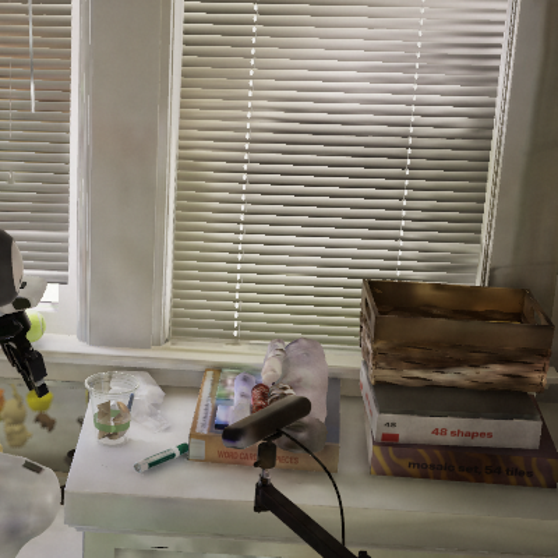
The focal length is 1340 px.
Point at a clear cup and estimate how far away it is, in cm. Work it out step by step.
Location: (115, 399)
Endpoints: (112, 372), (112, 446)
Size in pixels = 446 - 372 = 74 px
Physical size: about 12.9 cm
Depth = focal length * physical size / size in pixels = 1340 * 12.9 / 74 = 233.6 cm
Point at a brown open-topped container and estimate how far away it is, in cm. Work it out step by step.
Location: (415, 348)
Endpoints: (358, 331), (552, 341)
Size in pixels = sqrt((552 - 358)^2 + (341 - 331)^2) = 194 px
Physical size: about 33.9 cm
Depth = focal length * physical size / size in pixels = 1340 * 33.9 / 194 = 234.2 cm
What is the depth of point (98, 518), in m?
2.160
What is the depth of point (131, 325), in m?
2.530
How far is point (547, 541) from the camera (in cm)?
209.8
